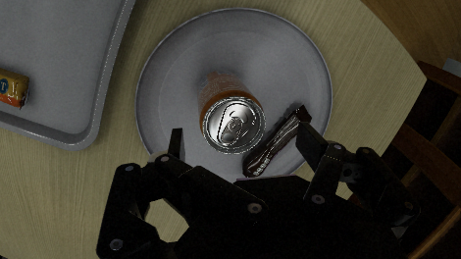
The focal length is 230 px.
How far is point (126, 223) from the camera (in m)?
0.078
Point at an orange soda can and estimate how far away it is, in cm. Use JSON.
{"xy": [239, 121], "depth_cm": 18.4}
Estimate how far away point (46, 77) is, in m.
0.229
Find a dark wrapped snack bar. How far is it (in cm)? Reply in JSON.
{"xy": [255, 164], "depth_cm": 31.1}
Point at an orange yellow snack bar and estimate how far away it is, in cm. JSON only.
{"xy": [19, 86], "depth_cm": 20.8}
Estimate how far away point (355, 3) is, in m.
0.204
